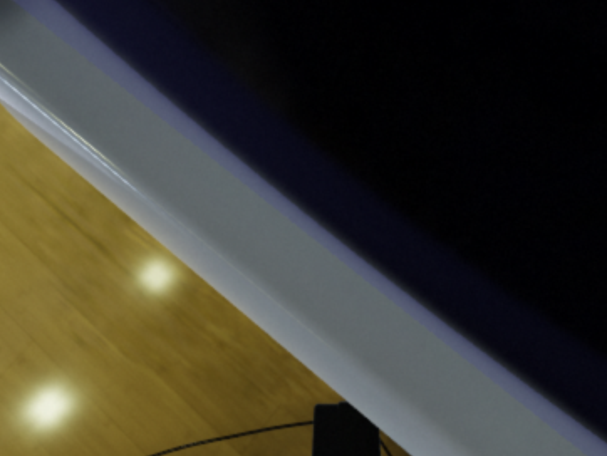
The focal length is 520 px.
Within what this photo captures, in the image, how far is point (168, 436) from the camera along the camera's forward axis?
1238 millimetres

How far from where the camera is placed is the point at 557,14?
16.5cm

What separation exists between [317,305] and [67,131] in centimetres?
1.7

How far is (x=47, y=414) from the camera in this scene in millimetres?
1274

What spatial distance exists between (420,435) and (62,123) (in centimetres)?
2.5

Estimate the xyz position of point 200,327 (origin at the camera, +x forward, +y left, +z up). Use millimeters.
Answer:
(1270, 237, -228)

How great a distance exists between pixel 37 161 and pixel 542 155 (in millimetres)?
1395

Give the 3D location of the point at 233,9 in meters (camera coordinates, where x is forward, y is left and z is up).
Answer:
(0.391, 0.054, 0.171)

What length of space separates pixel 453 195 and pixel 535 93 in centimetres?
20.2

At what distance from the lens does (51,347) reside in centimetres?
129.9

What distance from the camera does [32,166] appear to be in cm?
138.3

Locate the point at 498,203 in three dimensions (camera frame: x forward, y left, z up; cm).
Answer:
(35.9, -14.0, 1.8)

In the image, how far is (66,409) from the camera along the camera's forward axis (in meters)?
1.271

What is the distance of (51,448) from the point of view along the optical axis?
126.1 cm

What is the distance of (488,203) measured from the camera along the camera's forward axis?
0.373 metres

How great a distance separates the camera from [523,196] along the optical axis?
0.319m

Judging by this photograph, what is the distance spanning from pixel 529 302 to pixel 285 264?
580 millimetres

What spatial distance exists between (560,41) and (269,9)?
219mm
